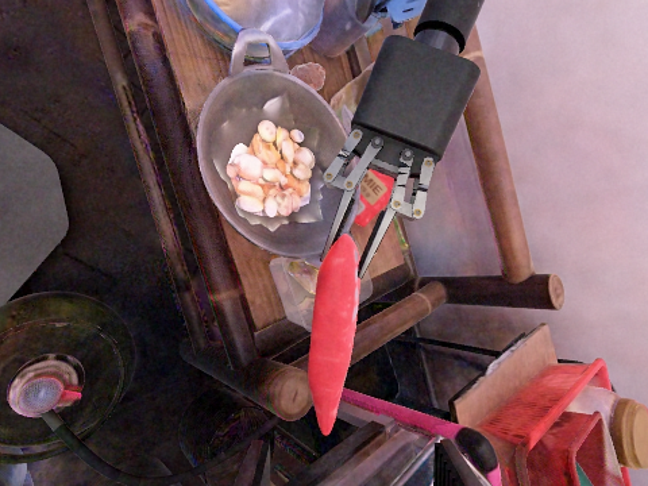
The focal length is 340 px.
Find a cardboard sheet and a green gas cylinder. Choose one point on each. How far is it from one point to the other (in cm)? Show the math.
Cardboard sheet: at (489, 389), depth ≈ 48.8 cm
Green gas cylinder: at (46, 330), depth ≈ 54.3 cm
Difference in the image plane ≈ 69.3 cm
Depth difference = 54.3 - 48.8 = 5.5 cm
Straight-line distance = √(difference in the image plane² + depth difference²) = √(69.3² + 5.5²) = 69.5 cm
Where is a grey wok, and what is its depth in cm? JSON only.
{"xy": [258, 87], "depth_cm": 55.0}
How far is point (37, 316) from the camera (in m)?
0.547
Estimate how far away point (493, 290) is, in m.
0.649
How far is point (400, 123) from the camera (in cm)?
28.7
